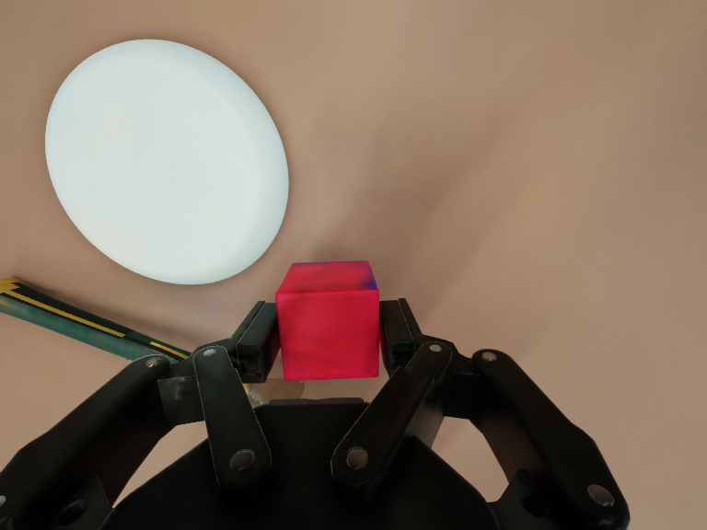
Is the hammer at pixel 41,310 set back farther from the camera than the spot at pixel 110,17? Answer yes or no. yes
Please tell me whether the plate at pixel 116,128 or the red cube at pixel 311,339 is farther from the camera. the plate
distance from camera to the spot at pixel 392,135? 9.1 in
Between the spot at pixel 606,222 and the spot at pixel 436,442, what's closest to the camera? the spot at pixel 606,222
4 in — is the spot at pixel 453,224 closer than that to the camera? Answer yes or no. no
